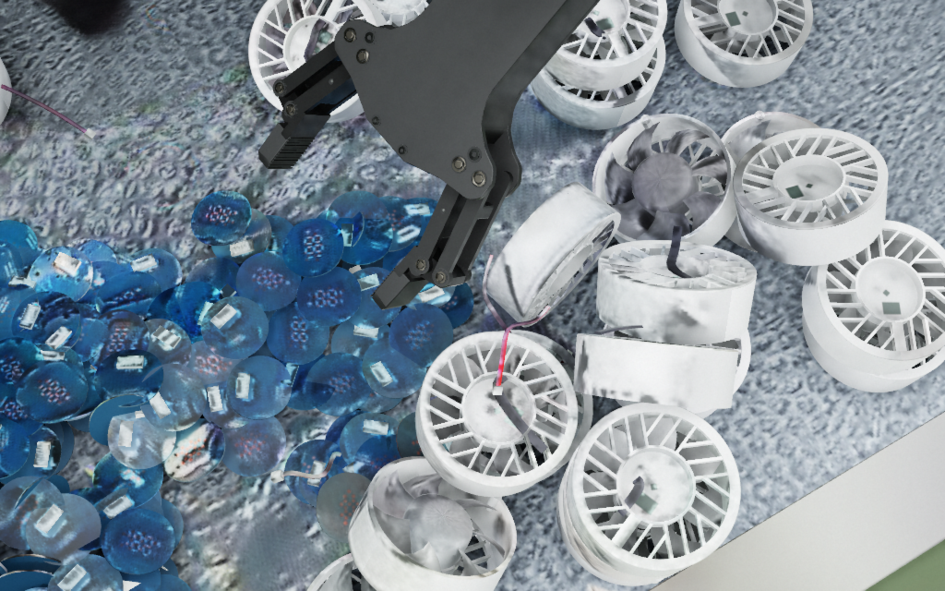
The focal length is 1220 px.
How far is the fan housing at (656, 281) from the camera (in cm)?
57.1
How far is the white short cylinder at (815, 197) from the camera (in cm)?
58.6
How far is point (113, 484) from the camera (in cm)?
59.5
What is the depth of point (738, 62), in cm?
68.3
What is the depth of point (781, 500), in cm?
62.4
